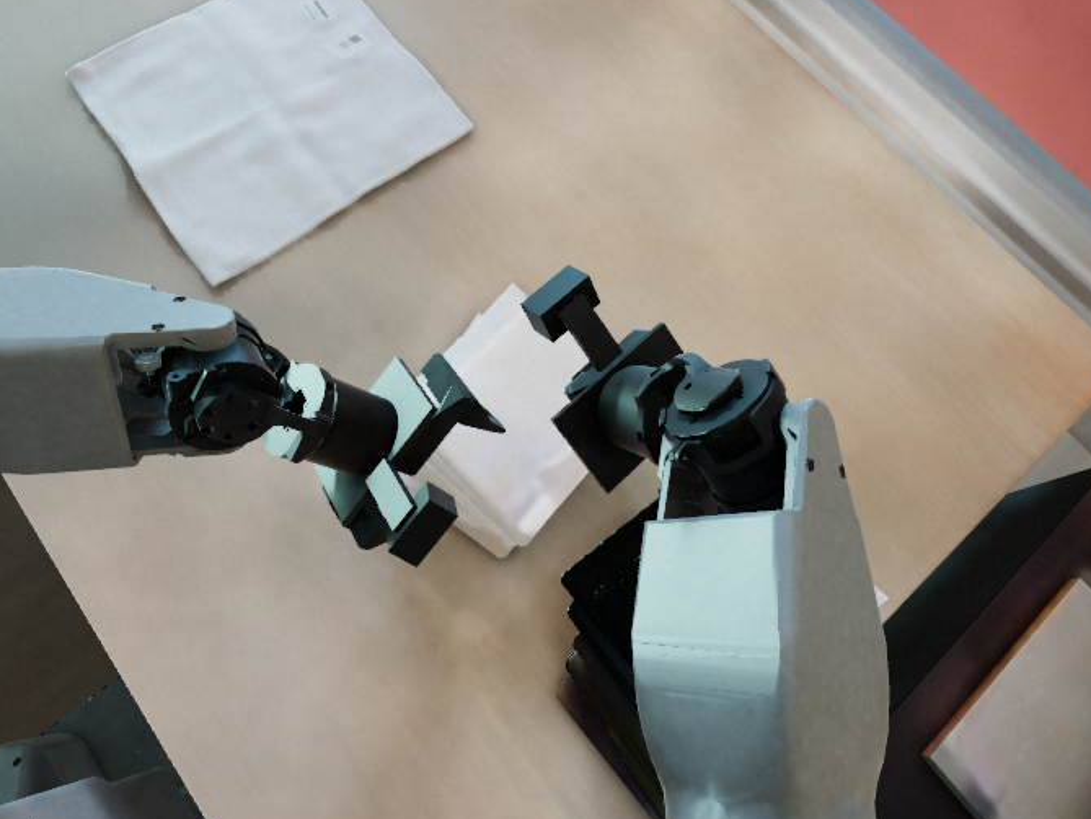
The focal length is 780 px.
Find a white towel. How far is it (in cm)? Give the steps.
Position in the image: (287, 141)
Endpoints: (138, 182), (385, 27)
Size in pixels = √((385 − 138)² + (182 − 27)²) = 292 px
Actual size ≈ 30.7 cm
Distance = focal length × actual size ÷ size in pixels = 780 × 30.7 ÷ 292 = 82.0 cm
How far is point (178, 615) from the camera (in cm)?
62.4
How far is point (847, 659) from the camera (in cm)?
34.9
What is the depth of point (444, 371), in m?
0.565
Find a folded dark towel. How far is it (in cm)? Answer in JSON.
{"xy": [609, 713], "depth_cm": 59.4}
